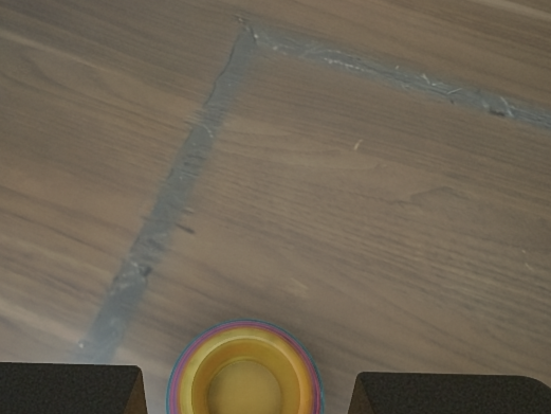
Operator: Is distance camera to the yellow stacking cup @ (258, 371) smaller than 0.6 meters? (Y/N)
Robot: Y
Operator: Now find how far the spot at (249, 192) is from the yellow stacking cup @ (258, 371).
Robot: Between the yellow stacking cup @ (258, 371) and the spot at (249, 192), the distance is 0.116 meters.
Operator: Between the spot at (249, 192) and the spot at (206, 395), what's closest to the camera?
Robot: Measured from the camera, the closer of the spot at (249, 192) and the spot at (206, 395) is the spot at (206, 395).
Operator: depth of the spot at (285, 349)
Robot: From the lens, the spot at (285, 349) is about 0.225 meters away.
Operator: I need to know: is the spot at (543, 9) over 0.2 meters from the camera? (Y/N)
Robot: Y
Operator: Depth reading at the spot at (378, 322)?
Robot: The spot at (378, 322) is at a depth of 0.297 meters.
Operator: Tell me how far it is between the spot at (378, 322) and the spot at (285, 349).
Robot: In the real scene, the spot at (378, 322) and the spot at (285, 349) are separated by 0.092 meters, point to point.
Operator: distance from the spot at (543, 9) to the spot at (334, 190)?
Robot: Taking depth into account, the spot at (543, 9) and the spot at (334, 190) are 0.235 meters apart.
